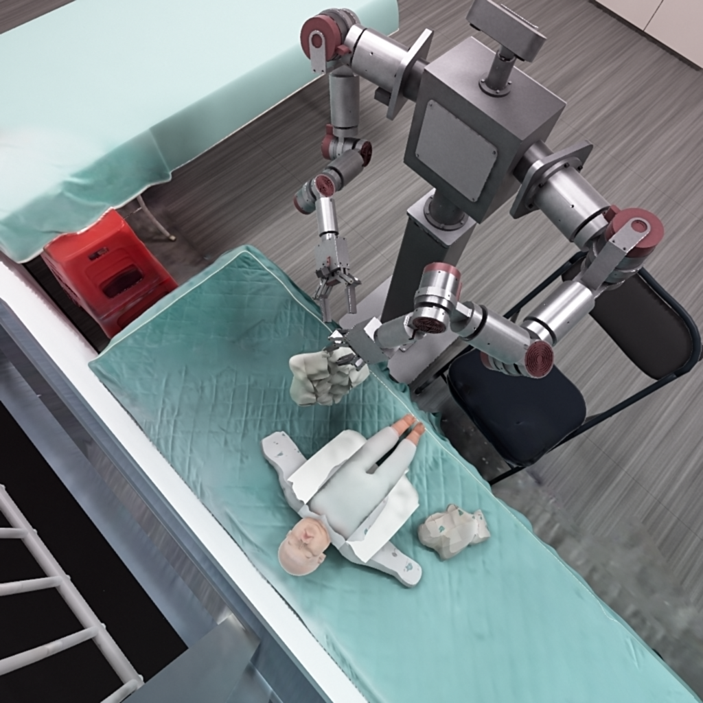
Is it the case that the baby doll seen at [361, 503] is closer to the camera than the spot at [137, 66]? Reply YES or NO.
YES.
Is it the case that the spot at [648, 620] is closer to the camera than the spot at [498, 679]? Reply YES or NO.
NO.
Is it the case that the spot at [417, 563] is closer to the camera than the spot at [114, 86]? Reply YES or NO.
YES.
